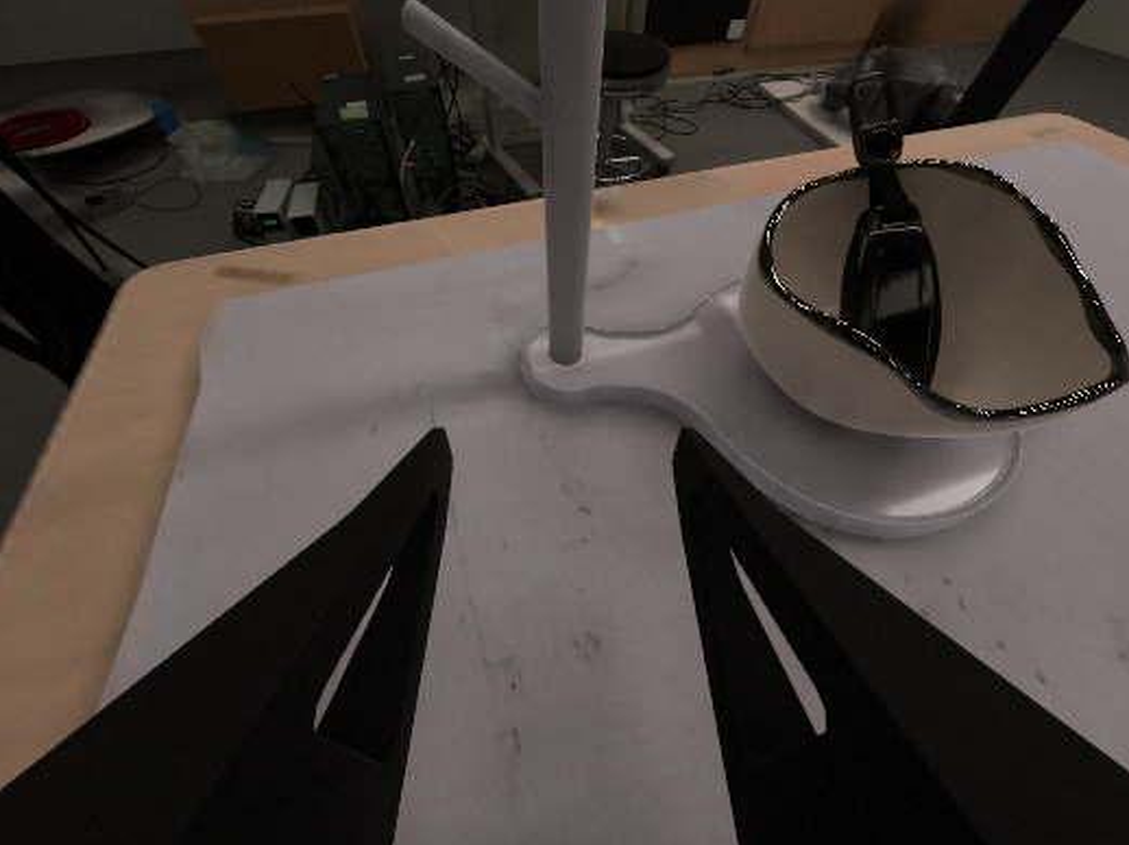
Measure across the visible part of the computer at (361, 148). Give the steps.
Physical size ≈ 19.5 cm
Endpoints: (329, 158), (394, 139)
Size in pixels = √((394 − 329)² + (158 − 139)²) = 68 px
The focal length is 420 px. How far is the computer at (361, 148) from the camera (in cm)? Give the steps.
Depth = focal length × physical size ÷ size in pixels = 420 × 19.5 ÷ 68 = 120.4 cm
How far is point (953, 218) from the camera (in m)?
0.21
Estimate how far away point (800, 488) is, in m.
0.19
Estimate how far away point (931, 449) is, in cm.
20.3
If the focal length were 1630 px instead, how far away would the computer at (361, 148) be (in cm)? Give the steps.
Depth = focal length × physical size ÷ size in pixels = 1630 × 19.5 ÷ 68 = 467.4 cm
